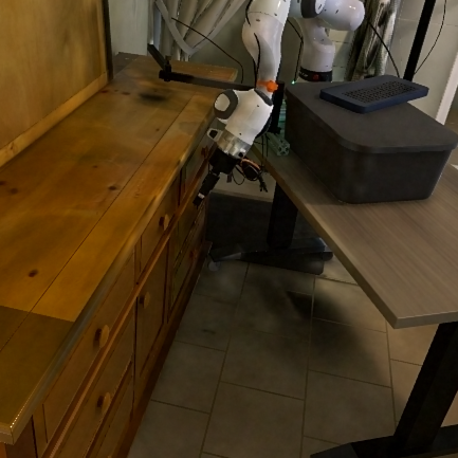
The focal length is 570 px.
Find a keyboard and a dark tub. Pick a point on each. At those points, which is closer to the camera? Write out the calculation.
Keyboard: pixel (372, 101), depth: about 168.1 cm
Dark tub: pixel (364, 173), depth: about 151.6 cm
Compare the depths: 151.6 < 168.1
Answer: dark tub
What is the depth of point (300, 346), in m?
2.158
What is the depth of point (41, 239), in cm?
111.8
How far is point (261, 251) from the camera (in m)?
2.469
